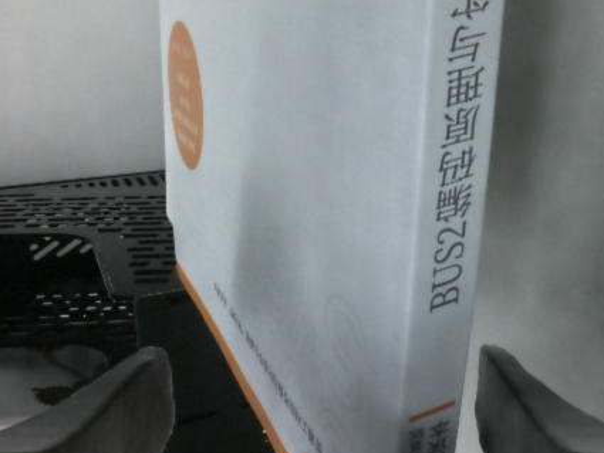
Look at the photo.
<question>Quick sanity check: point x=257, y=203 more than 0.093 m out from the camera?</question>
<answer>Yes</answer>
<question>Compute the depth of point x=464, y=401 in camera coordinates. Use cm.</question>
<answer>The camera is 25 cm from point x=464, y=401.</answer>
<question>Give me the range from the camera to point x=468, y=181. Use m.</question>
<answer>0.11 m, roughly.</answer>
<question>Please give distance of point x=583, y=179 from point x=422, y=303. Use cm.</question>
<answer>About 9 cm, straight-line.</answer>
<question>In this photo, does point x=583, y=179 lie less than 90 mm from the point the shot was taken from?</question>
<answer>No</answer>
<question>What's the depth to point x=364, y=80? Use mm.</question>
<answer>Approximately 114 mm.</answer>
